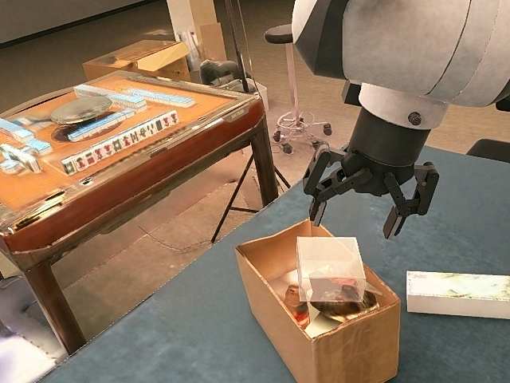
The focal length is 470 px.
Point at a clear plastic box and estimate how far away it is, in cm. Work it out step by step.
Position in the image: (319, 279)
Edges: (297, 269), (364, 269)
Size in pixels = 364 - 297 = 67 px
Physical size: about 8.7 cm
Distance = focal length * physical size / size in pixels = 470 * 8.7 / 67 = 61.0 cm
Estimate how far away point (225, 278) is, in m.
0.902
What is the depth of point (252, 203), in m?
2.497
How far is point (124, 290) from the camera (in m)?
2.054
